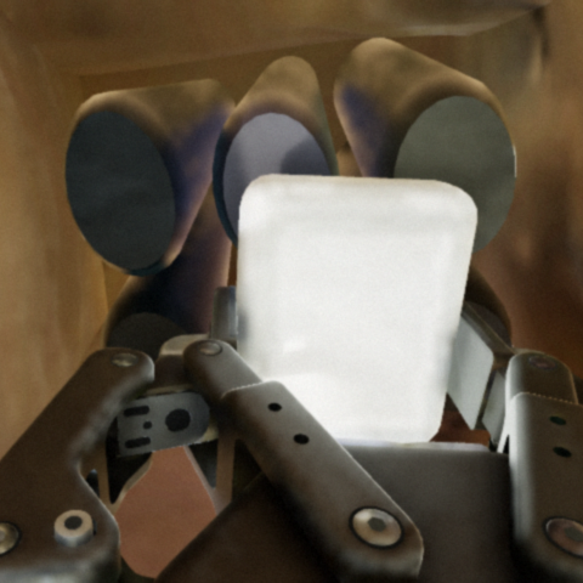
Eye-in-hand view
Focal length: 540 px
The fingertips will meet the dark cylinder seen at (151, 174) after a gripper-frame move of 0.058 meters left, 0.039 meters up and 0.020 meters forward.
